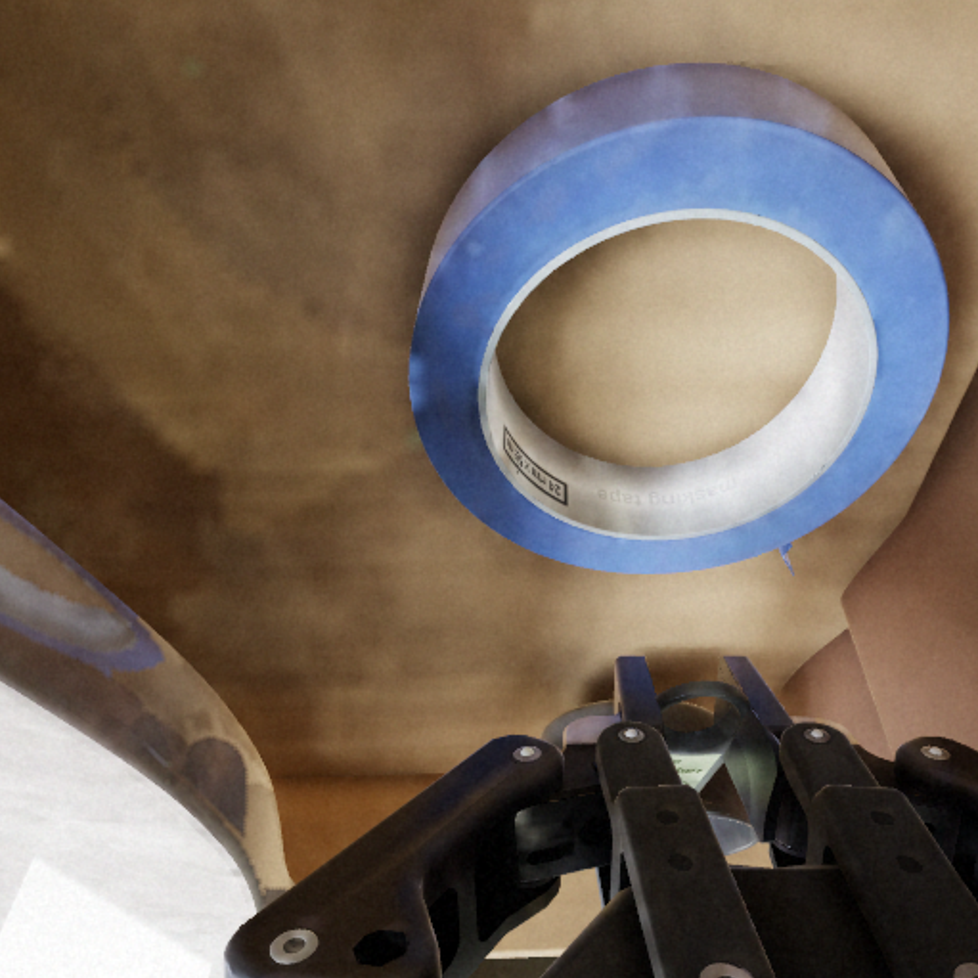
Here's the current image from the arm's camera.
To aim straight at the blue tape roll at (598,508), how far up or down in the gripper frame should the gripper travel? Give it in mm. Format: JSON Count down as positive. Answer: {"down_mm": -41}
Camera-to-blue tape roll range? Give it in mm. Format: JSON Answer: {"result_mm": 181}
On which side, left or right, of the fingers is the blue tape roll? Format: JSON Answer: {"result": "left"}
